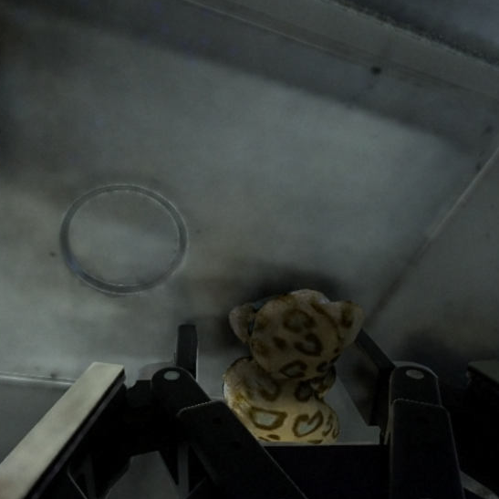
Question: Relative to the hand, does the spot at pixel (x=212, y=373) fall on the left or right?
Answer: left

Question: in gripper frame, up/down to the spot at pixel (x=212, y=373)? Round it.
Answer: 2 cm down

